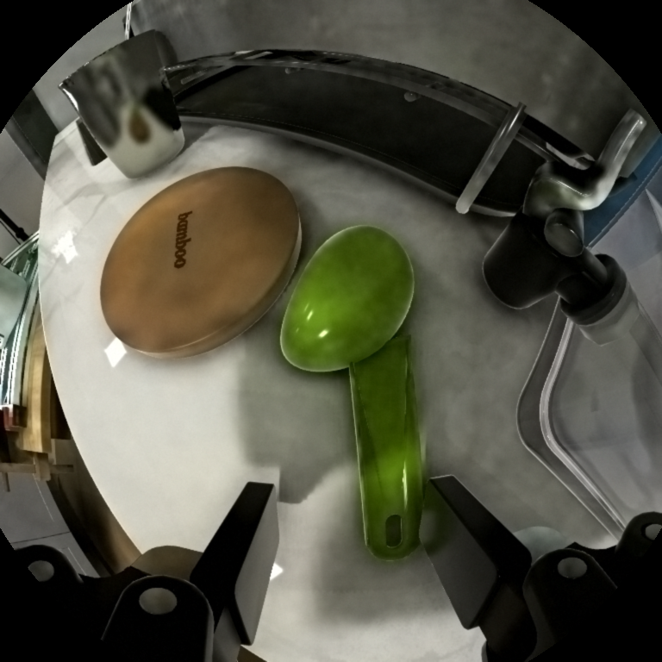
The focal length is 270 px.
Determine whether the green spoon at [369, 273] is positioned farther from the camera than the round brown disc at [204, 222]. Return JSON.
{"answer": false}
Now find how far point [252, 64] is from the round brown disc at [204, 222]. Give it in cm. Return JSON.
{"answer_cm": 11.2}
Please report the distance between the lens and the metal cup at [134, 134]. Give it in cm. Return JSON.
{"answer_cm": 9.8}
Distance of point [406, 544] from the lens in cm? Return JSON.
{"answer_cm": 6.2}
